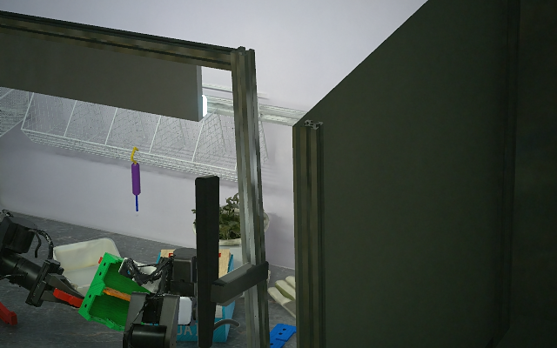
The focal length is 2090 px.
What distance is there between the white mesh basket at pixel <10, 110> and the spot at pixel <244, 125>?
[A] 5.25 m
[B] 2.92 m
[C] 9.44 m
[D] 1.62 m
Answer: [D]
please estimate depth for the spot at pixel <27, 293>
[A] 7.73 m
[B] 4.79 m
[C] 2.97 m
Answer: [B]
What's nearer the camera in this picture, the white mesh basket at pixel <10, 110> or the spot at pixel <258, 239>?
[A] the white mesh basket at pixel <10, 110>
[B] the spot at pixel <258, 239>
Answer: [B]
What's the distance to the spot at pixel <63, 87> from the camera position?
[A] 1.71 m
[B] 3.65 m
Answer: [B]
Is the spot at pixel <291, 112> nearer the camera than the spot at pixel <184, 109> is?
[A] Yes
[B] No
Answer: [B]
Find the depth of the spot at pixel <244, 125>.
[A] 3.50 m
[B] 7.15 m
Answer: [A]
